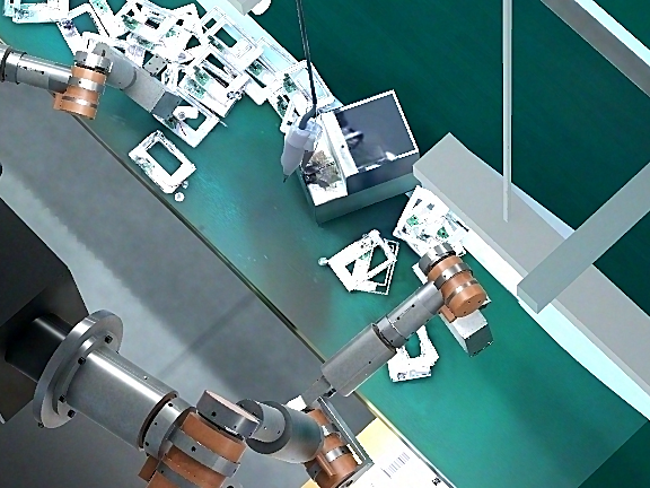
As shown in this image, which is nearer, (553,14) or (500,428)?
(500,428)

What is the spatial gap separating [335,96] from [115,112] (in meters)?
0.370

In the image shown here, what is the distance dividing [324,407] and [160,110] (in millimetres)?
665

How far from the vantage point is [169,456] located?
10.602 ft

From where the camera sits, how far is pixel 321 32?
418.9 centimetres

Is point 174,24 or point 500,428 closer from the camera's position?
point 500,428

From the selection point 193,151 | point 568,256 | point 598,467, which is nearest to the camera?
point 568,256

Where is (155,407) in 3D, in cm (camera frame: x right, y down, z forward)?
(-22.2, 21.3, 323.9)

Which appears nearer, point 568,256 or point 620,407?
point 568,256

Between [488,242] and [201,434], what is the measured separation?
540 millimetres

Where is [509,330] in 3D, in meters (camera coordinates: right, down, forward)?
(0.295, 0.138, 3.956)

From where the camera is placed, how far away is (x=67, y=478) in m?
4.219

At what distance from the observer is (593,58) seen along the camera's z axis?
4.136 meters

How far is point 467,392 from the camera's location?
392.0 cm

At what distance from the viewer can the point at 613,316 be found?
2816 millimetres

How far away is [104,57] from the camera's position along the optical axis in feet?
12.735

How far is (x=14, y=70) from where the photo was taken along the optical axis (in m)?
3.842

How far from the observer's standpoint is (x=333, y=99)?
4.112 m

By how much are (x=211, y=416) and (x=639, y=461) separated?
0.914 meters

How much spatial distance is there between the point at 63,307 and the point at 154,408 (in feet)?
0.695

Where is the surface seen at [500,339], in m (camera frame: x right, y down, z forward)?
(0.280, 0.152, 3.951)

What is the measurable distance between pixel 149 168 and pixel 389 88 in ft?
1.388

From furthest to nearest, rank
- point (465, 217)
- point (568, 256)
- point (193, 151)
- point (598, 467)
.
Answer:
point (193, 151) > point (598, 467) > point (465, 217) > point (568, 256)
